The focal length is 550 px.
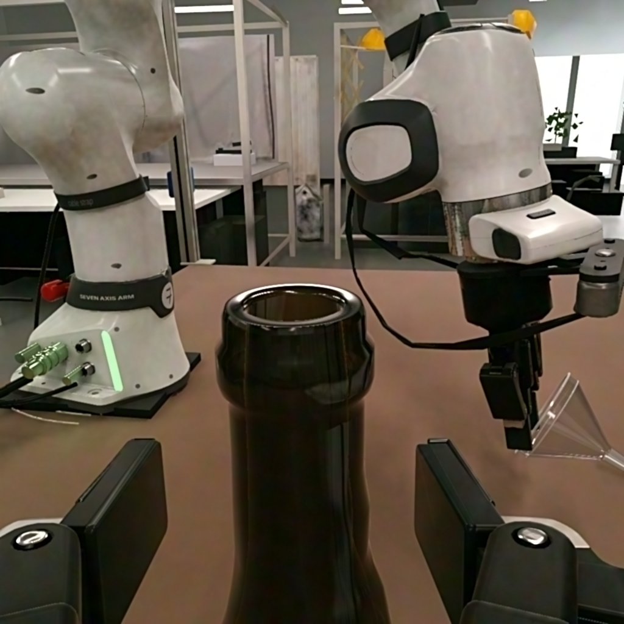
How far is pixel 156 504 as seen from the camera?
118 mm

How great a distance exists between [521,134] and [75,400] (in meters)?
0.561

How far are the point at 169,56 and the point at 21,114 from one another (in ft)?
2.622

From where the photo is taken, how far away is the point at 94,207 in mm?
601

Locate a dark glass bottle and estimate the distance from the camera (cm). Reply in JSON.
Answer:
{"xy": [320, 358], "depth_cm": 9.9}

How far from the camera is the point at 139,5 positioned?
1.857 ft

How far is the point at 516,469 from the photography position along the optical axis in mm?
548

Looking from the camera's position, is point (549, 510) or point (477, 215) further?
point (549, 510)

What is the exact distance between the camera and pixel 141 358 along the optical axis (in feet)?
2.202

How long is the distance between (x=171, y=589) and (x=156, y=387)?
30.6 cm

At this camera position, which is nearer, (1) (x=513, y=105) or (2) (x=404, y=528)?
(1) (x=513, y=105)

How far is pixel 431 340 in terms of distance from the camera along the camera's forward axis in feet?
2.843

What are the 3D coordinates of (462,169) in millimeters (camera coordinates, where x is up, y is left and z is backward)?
(114, -119, -437)

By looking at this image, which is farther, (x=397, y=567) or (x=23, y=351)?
(x=23, y=351)

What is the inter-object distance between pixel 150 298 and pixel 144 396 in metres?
0.121

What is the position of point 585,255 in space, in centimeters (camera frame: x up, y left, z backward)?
(4.6, -22.1, -44.3)

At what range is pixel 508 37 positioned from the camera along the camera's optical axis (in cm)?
40.2

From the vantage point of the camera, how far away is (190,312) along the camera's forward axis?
1.015m
